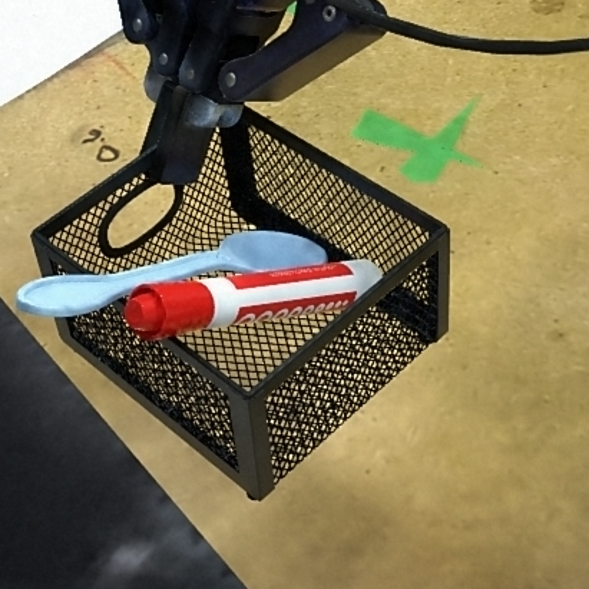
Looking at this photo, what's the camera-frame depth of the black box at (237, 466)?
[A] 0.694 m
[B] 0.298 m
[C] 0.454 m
[C] 0.454 m
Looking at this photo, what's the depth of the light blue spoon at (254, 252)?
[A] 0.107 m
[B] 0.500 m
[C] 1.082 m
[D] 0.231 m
[B] 0.500 m
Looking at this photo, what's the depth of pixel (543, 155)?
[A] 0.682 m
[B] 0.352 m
[A] 0.682 m
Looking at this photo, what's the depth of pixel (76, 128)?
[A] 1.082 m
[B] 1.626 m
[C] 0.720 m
[C] 0.720 m
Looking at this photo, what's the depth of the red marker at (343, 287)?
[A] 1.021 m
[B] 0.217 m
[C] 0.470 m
[C] 0.470 m
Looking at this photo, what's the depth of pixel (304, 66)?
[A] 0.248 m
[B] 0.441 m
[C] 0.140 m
[B] 0.441 m
